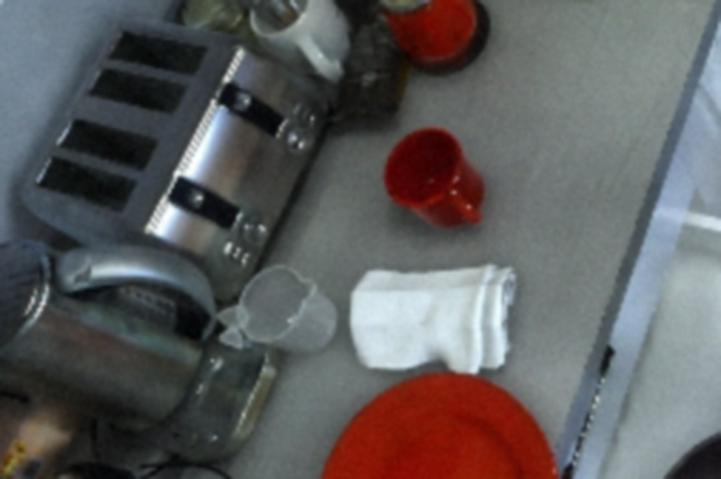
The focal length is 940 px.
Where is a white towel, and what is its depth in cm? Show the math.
Location: (380, 300)
Endpoints: (433, 271), (433, 358)
Apparent size = 358 − 271 = 87 px
True size ≈ 9.1 cm
Distance from the camera = focal length × true size ÷ apparent size = 940 × 9.1 ÷ 87 = 98.3 cm
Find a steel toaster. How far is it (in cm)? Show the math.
Location: (223, 143)
Endpoints: (75, 97), (293, 205)
Apparent size = √((293 − 75)² + (205 − 97)²) = 243 px
True size ≈ 27.9 cm
Distance from the camera = focal length × true size ÷ apparent size = 940 × 27.9 ÷ 243 = 107.9 cm
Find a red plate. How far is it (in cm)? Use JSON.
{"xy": [411, 471], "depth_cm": 93.1}
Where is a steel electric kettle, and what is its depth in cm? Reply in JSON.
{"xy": [12, 303], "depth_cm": 87.6}
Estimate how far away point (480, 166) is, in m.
1.06
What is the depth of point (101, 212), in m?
1.00
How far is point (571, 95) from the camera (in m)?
1.05
